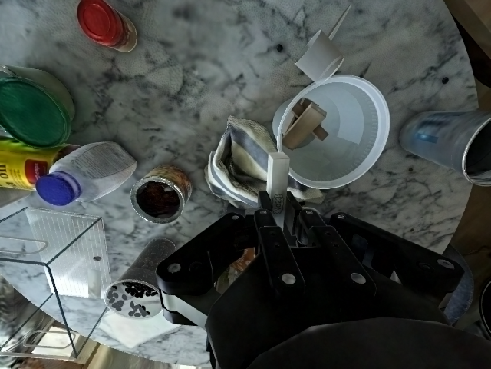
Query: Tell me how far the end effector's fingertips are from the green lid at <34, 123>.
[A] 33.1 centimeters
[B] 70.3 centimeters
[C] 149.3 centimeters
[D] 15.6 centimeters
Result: A
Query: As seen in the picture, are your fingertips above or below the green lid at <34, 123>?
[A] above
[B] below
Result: B
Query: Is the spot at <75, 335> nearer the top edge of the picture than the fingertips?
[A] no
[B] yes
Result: A
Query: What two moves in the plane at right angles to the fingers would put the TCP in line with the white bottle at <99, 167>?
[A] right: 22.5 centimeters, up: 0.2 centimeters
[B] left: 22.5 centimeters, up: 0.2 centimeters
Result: B
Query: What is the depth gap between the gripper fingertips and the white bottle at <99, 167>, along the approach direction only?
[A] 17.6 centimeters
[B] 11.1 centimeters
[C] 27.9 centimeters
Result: B
